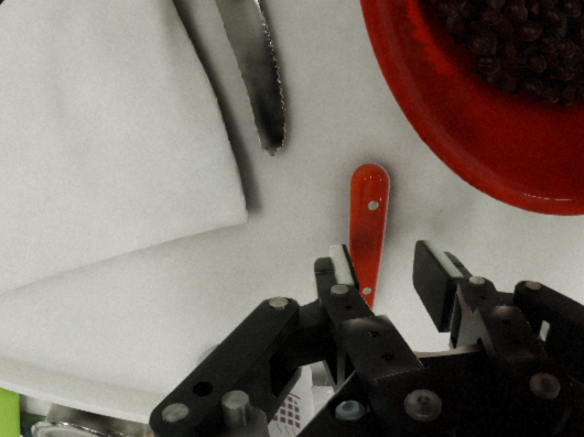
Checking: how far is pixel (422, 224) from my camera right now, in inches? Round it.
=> It's roughly 8in from the lens.
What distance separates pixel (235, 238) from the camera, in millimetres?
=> It's about 200mm away.
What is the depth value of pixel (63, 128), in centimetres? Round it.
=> The depth is 16cm.
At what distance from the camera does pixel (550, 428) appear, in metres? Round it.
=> Looks like 0.06m.
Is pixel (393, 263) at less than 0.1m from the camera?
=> No.
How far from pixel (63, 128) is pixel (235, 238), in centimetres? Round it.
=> My estimate is 10cm.
